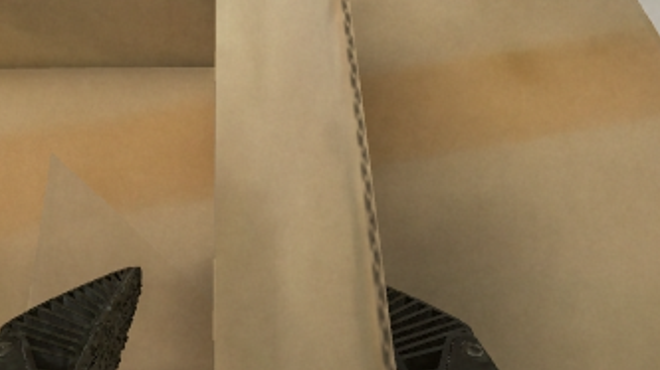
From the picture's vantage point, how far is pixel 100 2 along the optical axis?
0.218m

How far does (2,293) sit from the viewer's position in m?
0.216

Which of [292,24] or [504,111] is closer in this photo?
[292,24]

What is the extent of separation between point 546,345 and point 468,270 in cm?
4.9

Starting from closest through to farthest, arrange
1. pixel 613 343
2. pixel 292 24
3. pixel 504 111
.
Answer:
pixel 292 24 → pixel 613 343 → pixel 504 111

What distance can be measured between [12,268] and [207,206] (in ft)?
0.357

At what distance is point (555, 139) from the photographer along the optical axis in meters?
0.315

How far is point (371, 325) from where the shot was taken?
0.268 ft

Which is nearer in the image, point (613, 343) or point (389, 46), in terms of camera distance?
point (613, 343)

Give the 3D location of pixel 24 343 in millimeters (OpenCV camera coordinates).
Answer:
(-79, 42, 109)

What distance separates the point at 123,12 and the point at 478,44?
0.223m

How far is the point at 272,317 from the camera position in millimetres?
117

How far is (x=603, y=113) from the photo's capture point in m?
0.328

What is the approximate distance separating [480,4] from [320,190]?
28.5cm

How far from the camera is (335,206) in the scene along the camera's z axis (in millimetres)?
95

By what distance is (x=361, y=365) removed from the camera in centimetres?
8.3

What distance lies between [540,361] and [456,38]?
0.192 m

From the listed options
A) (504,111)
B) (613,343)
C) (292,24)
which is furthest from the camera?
(504,111)

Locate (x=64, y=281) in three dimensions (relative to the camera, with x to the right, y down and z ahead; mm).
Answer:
(-139, 52, 225)

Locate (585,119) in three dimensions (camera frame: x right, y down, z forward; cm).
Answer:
(14.6, -4.0, 32.4)

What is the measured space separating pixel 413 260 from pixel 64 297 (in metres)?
0.186

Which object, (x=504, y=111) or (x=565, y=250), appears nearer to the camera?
(x=565, y=250)

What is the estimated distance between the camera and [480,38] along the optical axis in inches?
13.02
